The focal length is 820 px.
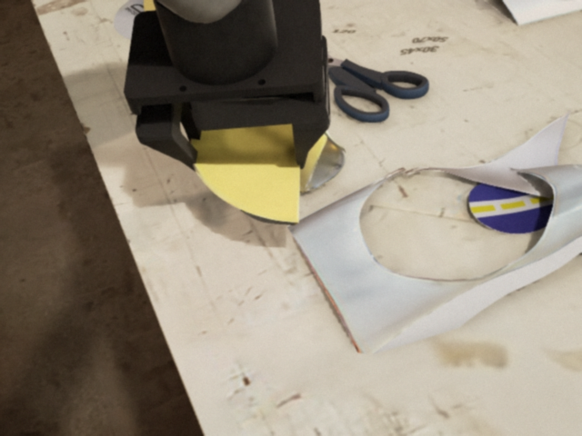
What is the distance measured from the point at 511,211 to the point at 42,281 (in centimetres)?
162.8

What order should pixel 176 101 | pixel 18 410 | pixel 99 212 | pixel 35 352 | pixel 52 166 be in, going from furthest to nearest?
pixel 52 166 > pixel 99 212 > pixel 35 352 > pixel 18 410 > pixel 176 101

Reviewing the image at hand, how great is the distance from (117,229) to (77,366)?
434 mm

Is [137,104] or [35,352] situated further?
[35,352]

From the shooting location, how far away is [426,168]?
21.15 inches

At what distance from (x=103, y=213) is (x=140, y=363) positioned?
54.0 cm

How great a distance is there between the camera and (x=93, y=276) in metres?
1.934

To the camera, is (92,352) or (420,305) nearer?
(420,305)

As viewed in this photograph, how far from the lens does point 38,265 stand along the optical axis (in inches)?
78.49

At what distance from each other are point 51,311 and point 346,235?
4.923 feet

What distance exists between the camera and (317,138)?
447mm

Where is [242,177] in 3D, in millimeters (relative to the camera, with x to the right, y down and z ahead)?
(-29, -24, 480)

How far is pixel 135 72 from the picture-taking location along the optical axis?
424 millimetres

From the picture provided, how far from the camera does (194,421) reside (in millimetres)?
1575

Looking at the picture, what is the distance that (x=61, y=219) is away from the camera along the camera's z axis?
211.9 centimetres

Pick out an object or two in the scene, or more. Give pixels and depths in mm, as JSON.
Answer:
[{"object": "blue handled scissors", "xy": [342, 72], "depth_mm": 639}, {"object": "white paper offcut", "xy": [390, 305], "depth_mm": 449}]

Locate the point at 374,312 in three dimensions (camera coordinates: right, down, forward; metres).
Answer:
(0.046, 0.052, 0.448)

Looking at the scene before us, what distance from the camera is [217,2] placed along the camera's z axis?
1.199ft
